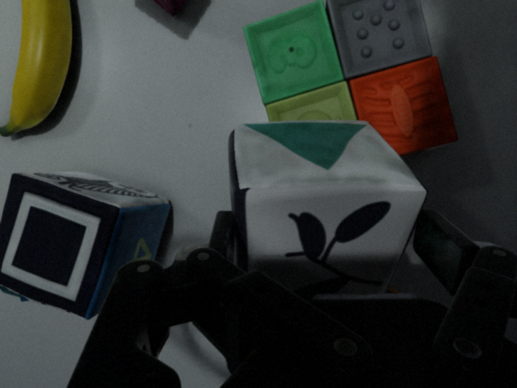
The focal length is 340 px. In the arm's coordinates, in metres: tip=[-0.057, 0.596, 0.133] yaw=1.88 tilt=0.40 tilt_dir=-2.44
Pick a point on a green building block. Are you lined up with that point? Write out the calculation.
Green building block: pixel (296, 67)
Going straight down, the gripper lands at: (317, 209)
Gap right in the picture: about -0.013 m
Gap up in the picture: about 0.093 m
Picture right, in the arm's axes = (cos(yaw), sin(yaw)) = (cos(1.88), sin(1.88)) = (-0.304, 0.953)
Picture up, in the arm's axes = (-sin(yaw), cos(yaw)) = (-0.953, -0.304)
Move = gap right * picture right + gap up * picture up = -0.013 * (-0.304, 0.953) + 0.093 * (-0.953, -0.304) = (-0.085, -0.041) m
New position = tip + move = (-0.057, 0.596) + (-0.085, -0.041) = (-0.142, 0.555) m
Distance to move = sqrt((-0.085)^2 + (-0.041)^2) = 0.094 m
Lined up (within 0.02 m)? 0.094 >= 0.02, so no
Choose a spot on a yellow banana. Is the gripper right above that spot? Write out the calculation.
Yellow banana: pixel (27, 110)
Going straight down, the gripper lands at: (317, 209)
Gap right in the picture: about -0.231 m
Gap up in the picture: about 0.078 m
Picture right, in the arm's axes = (cos(yaw), sin(yaw)) = (cos(1.88), sin(1.88)) = (-0.304, 0.953)
Picture up, in the arm's axes = (-sin(yaw), cos(yaw)) = (-0.953, -0.304)
Move = gap right * picture right + gap up * picture up = -0.231 * (-0.304, 0.953) + 0.078 * (-0.953, -0.304) = (-0.004, -0.244) m
New position = tip + move = (-0.057, 0.596) + (-0.004, -0.244) = (-0.061, 0.352) m
Distance to move = sqrt((-0.004)^2 + (-0.244)^2) = 0.244 m
Lined up (within 0.02 m)? 0.244 >= 0.02, so no
